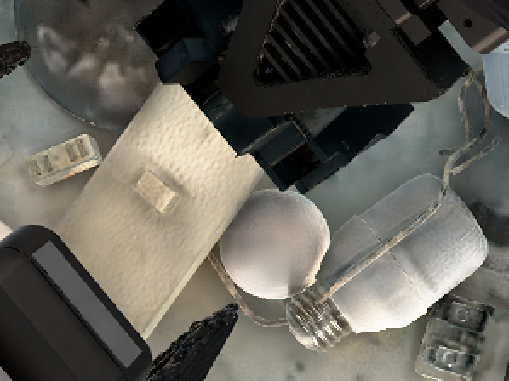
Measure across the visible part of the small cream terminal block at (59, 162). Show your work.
True size ~ 3.1 cm
Edge pixels: (30, 174), (98, 146)
Size in pixels = sqrt((98 - 30)**2 + (174 - 146)**2) = 74 px
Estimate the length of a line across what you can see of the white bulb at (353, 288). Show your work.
True size ~ 8.6 cm
Edge pixels: (291, 330), (469, 211)
Size in pixels = sqrt((469 - 291)**2 + (330 - 211)**2) = 214 px
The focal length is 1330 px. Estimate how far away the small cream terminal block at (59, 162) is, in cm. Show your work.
Depth = focal length * true size / size in pixels = 1330 * 3.1 / 74 = 55.7 cm
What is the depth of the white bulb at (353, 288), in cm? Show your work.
Depth = focal length * true size / size in pixels = 1330 * 8.6 / 214 = 53.4 cm
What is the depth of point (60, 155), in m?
0.585
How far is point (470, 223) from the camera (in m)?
0.537
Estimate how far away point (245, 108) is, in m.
0.396
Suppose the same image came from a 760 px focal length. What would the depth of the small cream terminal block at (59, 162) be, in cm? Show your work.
Depth = focal length * true size / size in pixels = 760 * 3.1 / 74 = 31.8 cm
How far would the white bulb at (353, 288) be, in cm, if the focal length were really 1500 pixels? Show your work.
Depth = focal length * true size / size in pixels = 1500 * 8.6 / 214 = 60.3 cm
